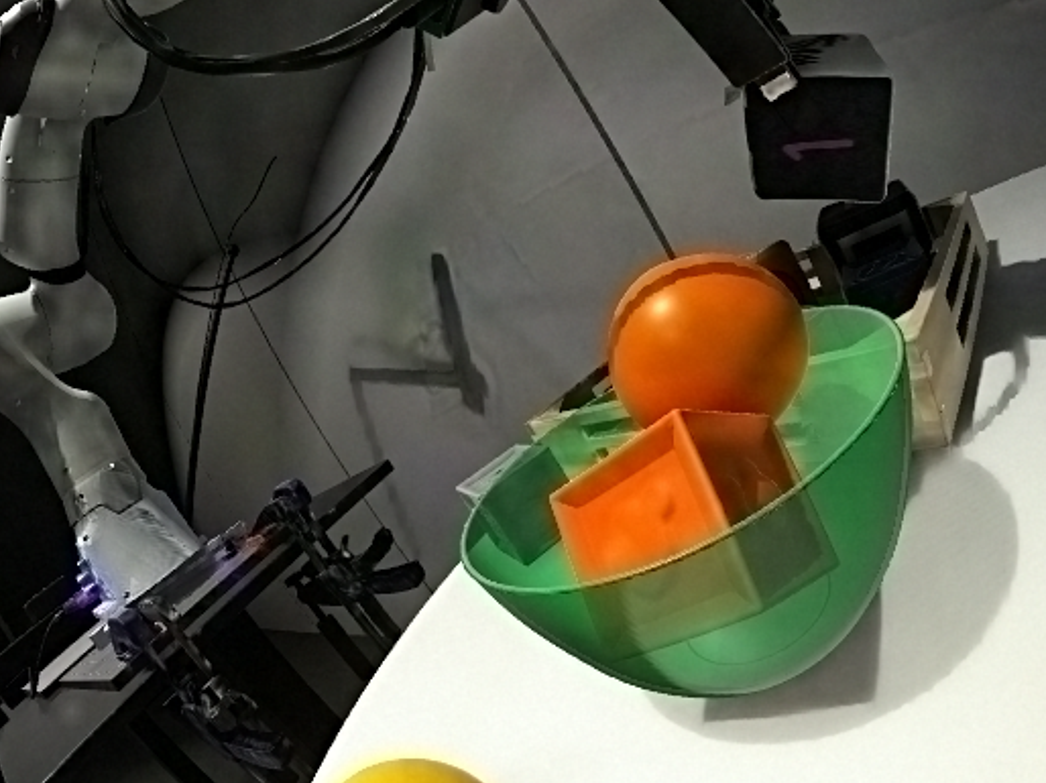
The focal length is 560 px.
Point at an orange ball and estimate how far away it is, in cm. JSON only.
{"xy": [692, 312], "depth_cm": 17.0}
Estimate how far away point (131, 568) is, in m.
0.419
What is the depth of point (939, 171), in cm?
70.6
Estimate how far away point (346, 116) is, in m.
1.081
